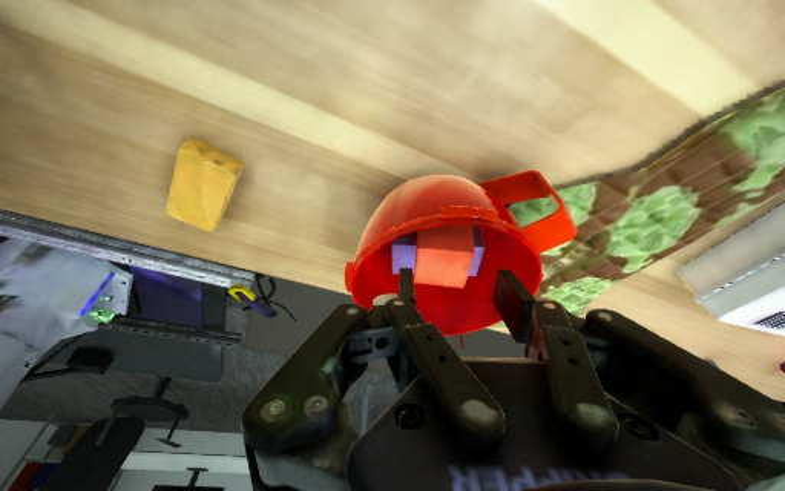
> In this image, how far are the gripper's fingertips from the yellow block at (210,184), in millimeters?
192 mm
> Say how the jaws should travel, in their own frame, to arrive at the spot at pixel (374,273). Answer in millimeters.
left: 51 mm, down: 37 mm and forward: 93 mm
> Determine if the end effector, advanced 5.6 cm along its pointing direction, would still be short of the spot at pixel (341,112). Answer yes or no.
yes
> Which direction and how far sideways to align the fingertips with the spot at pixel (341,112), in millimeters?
left: 70 mm
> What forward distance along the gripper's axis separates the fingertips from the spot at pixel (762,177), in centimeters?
8.2 cm
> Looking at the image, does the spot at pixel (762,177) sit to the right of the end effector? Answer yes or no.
yes
